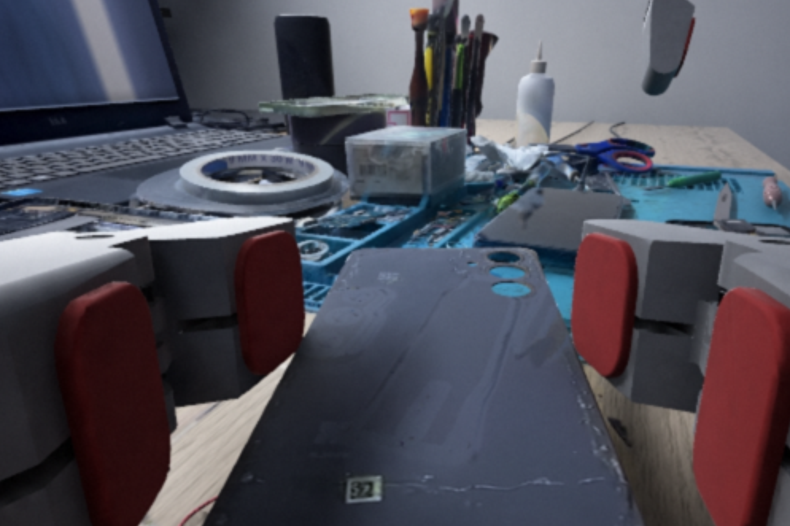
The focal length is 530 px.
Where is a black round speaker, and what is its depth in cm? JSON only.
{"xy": [317, 70], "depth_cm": 74.9}
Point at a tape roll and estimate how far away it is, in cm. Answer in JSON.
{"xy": [256, 194], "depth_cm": 33.5}
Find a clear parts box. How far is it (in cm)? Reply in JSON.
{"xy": [414, 175], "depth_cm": 35.8}
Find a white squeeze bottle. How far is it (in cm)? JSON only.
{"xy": [538, 107], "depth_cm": 60.8}
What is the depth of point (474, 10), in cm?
105.1
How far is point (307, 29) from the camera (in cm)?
72.2
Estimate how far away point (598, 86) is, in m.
1.04
